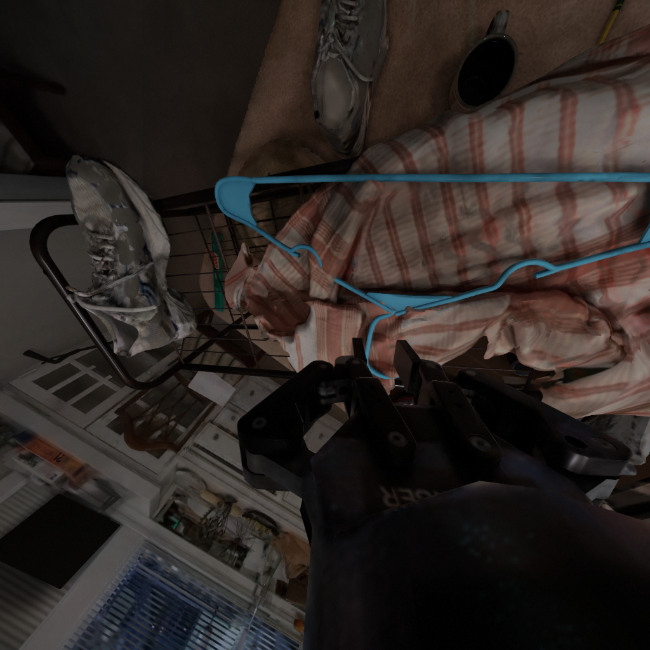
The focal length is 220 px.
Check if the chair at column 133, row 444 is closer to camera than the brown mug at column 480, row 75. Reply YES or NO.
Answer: NO
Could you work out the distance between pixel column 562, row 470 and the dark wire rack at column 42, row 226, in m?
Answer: roughly 0.519 meters
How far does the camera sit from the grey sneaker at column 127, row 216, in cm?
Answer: roughly 27.6 centimeters
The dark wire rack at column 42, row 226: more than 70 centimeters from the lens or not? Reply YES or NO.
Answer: NO
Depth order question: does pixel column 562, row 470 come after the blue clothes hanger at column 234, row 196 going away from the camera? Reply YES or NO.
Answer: NO
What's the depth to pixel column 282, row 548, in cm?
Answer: roughly 140.5 centimeters
